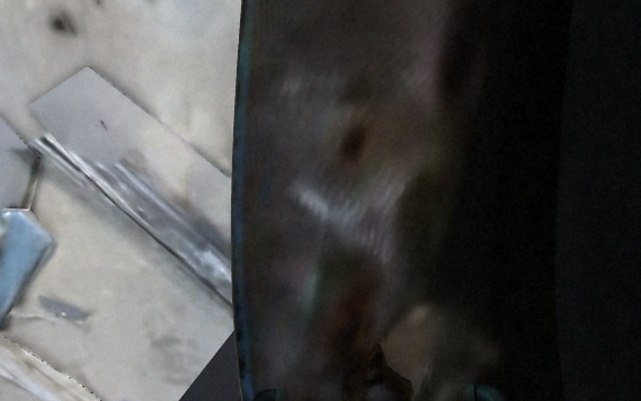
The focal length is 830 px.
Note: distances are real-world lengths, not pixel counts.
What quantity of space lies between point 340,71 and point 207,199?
107.8 centimetres

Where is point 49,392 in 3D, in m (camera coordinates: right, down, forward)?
(-0.428, 0.304, 1.360)

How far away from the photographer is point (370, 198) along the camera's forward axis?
94 mm

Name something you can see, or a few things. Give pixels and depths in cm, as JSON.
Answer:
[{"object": "light blue scrap", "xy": [7, 270], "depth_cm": 128.2}]

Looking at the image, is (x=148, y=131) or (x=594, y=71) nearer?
(x=594, y=71)

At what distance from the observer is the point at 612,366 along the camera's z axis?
0.469 ft

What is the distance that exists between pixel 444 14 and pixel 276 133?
2.3 cm

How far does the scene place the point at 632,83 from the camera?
0.119m

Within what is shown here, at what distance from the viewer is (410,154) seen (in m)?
0.093

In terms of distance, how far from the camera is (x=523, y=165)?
0.104 meters

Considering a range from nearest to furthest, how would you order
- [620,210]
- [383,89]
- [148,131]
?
[383,89]
[620,210]
[148,131]

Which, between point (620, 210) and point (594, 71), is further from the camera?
point (620, 210)

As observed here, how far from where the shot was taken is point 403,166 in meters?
0.094

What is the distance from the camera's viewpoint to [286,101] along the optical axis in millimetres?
92

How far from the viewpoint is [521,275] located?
0.112 metres

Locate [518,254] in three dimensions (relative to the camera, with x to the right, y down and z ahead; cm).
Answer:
(2.7, 0.7, 11.0)

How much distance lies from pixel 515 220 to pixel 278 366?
36 millimetres

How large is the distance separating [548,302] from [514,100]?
0.120 ft
